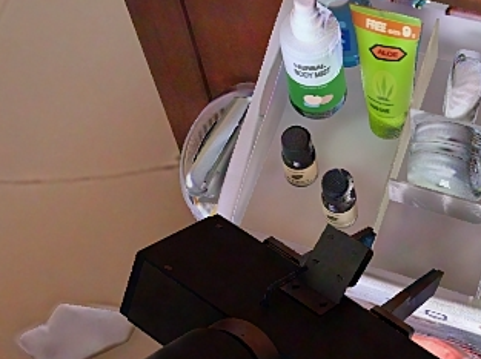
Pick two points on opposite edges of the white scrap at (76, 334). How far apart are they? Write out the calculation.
True span ≈ 6.4 cm
Edges: (58, 305), (92, 358)
Apparent span = sqrt((92 - 58)^2 + (358 - 305)^2) = 63 px
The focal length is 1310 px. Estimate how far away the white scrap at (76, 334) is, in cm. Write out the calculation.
Depth = focal length * true span / apparent span = 1310 * 6.4 / 63 = 133.1 cm
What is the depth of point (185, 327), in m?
0.69
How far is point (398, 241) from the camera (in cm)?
89.5
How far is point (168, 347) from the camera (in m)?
0.64
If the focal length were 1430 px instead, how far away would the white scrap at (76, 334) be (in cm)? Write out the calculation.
Depth = focal length * true span / apparent span = 1430 * 6.4 / 63 = 145.3 cm
